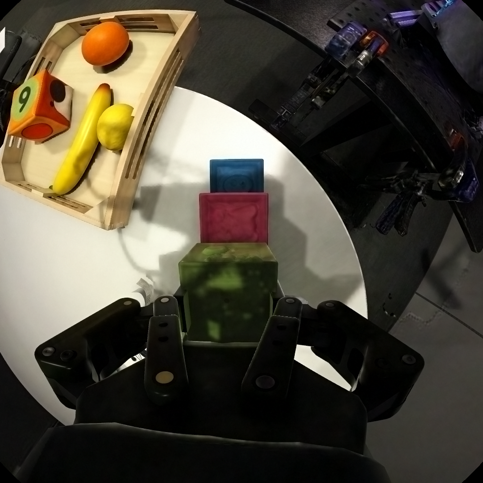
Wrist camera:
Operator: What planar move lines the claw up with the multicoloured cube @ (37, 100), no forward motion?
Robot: 26 cm left and 21 cm up.
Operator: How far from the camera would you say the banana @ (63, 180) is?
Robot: About 23 cm.
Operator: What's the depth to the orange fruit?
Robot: About 17 cm.
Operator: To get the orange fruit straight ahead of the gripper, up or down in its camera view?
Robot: Up.
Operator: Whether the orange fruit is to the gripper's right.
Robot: No.
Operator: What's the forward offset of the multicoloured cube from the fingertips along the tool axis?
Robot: About 5 cm.
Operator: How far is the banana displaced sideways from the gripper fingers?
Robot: 23 cm left.
